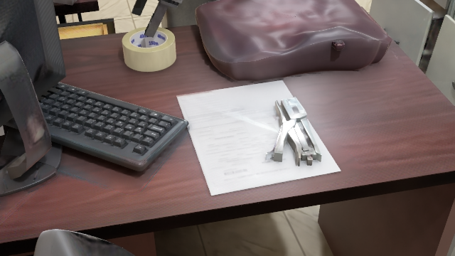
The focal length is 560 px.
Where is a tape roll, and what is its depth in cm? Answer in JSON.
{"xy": [134, 50], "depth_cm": 113.8}
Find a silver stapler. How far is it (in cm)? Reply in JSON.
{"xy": [303, 146], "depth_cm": 94.3}
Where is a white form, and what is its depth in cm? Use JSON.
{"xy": [229, 145], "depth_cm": 97.2}
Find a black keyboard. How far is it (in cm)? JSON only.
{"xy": [130, 132], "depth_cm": 94.7}
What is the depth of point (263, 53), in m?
1.087
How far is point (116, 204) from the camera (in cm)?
86.5
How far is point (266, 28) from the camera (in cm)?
118.4
